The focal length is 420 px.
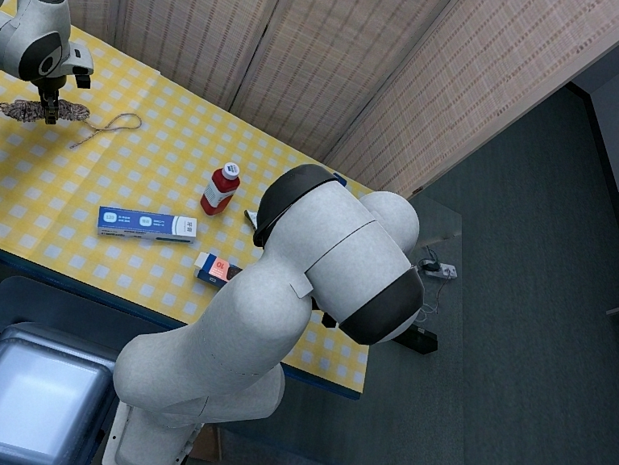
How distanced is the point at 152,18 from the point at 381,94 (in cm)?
89.7

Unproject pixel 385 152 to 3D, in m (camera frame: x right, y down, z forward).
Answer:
(0.292, -0.304, 1.620)

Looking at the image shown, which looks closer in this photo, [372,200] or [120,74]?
[372,200]

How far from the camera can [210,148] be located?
4.238 feet

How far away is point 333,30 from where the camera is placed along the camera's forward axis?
147.9 cm

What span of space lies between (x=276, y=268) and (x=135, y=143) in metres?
0.909

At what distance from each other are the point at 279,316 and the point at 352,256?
95 millimetres

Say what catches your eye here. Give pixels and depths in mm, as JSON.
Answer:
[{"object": "blue cookie box", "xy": [225, 272], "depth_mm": 1038}, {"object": "red bottle", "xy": [213, 190], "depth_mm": 1098}]

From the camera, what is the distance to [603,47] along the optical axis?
96.8 cm

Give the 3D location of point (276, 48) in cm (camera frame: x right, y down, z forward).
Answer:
(-12.0, -67.2, 154.9)

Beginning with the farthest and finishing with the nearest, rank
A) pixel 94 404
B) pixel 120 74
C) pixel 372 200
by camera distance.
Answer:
1. pixel 120 74
2. pixel 94 404
3. pixel 372 200

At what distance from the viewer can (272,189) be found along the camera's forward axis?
1.513 ft

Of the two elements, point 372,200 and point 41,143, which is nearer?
point 372,200

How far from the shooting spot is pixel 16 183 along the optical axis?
991 mm

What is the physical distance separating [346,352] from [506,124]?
0.771 m

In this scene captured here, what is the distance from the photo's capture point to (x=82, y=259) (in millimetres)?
981

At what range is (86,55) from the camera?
0.922 m

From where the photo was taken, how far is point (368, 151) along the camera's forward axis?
1.723 meters
